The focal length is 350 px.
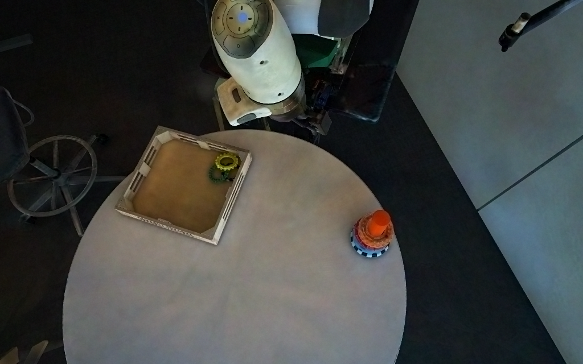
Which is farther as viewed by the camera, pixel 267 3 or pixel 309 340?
pixel 309 340

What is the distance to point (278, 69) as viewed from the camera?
40.7 cm

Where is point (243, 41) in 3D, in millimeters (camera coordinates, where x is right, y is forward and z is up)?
(-49, 364, 147)

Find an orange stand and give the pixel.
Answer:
[374,228]

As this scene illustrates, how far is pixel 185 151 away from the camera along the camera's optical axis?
109.2 cm

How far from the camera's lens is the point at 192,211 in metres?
1.015

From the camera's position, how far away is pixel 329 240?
3.180 ft

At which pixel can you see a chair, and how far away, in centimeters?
(15, 151), 149.7 centimeters

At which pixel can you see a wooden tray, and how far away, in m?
(168, 182), 1.053 m

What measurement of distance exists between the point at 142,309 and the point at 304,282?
436 mm

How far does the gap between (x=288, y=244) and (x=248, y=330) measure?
242mm

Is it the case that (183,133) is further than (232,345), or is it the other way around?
(183,133)

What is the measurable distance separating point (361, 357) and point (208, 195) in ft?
1.960

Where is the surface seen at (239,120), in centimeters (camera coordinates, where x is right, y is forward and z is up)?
(-7.7, 51.7, 9.1)

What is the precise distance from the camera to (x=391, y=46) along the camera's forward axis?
1201mm

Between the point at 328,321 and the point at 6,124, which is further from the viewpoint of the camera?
the point at 6,124

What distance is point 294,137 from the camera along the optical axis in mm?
1097

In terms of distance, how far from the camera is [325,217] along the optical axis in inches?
39.15

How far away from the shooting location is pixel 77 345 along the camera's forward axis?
0.896 m

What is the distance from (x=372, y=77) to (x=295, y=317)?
783mm
